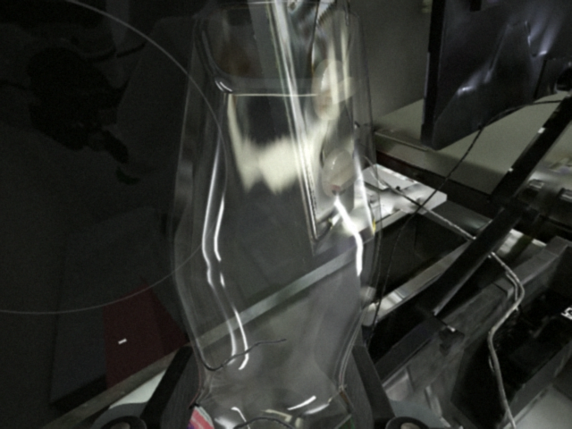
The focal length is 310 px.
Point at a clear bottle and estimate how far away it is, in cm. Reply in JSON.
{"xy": [251, 292], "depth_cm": 9.6}
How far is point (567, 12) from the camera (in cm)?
43.6
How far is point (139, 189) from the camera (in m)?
0.22
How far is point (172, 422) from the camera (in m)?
0.09
